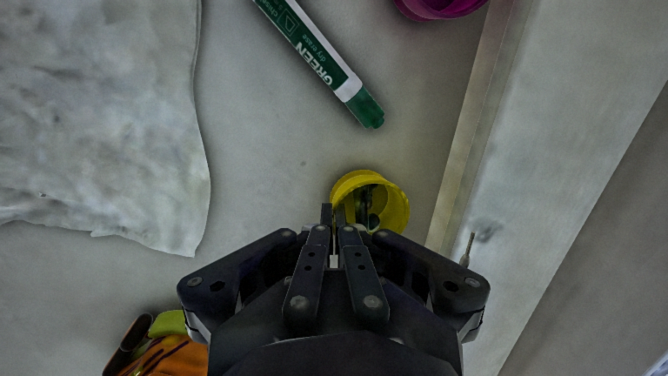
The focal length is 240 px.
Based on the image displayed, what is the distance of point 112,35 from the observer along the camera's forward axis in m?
0.136

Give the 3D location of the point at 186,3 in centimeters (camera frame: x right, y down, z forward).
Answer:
(-8.3, -10.3, 13.7)

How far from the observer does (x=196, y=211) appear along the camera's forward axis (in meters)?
0.178

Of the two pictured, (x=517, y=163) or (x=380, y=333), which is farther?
(x=517, y=163)

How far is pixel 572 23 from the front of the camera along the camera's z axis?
104mm

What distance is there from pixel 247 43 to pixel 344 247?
138 mm

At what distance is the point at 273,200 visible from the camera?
0.656ft

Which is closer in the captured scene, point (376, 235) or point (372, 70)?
point (376, 235)

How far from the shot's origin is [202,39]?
14.8cm

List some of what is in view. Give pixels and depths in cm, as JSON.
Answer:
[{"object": "green marker", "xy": [337, 75], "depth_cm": 15.0}]

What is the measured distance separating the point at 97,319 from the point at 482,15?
40.2 centimetres

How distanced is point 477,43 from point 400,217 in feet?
0.447

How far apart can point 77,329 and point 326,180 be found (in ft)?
0.884

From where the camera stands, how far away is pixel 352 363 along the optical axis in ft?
0.149

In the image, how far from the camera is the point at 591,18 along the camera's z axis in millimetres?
105

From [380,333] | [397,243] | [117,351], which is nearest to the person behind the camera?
[380,333]

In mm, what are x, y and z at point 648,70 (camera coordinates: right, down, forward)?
(154, -58, 119)

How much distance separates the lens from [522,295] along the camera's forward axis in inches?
7.08
